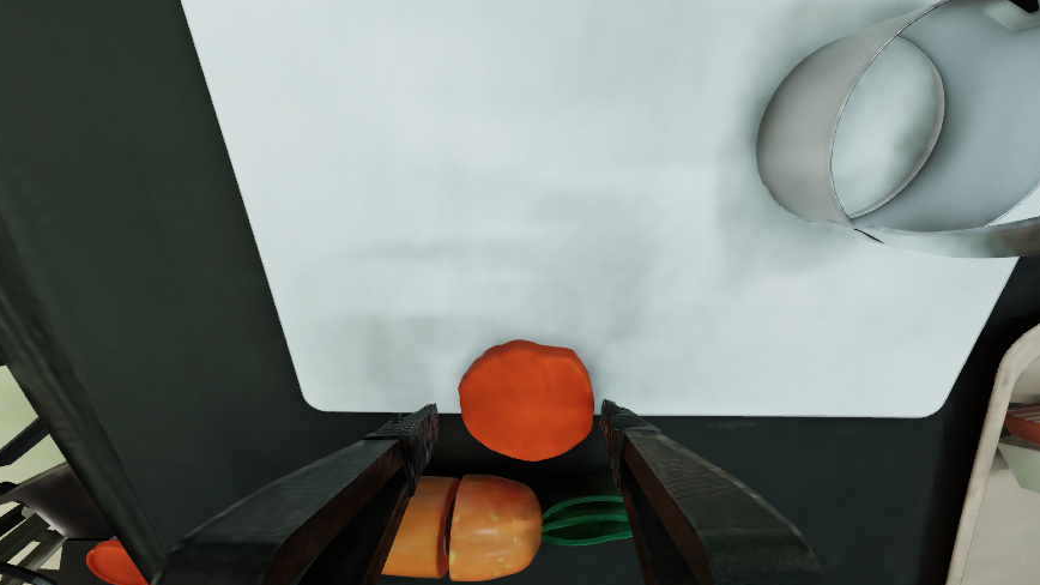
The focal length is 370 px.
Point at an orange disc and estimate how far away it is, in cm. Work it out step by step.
Location: (507, 416)
Opposite edges: (457, 387), (594, 413)
Apparent size = sqrt((594 - 457)^2 + (413 - 387)^2) = 139 px
Physical size: about 5.6 cm
Distance = focal length * physical size / apparent size = 370 * 5.6 / 139 = 14.9 cm
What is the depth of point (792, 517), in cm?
19.1
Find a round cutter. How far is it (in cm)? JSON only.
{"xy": [985, 104], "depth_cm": 10.1}
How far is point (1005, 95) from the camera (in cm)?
9.6
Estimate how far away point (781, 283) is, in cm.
13.6
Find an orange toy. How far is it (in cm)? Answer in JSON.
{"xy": [506, 540], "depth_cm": 14.7}
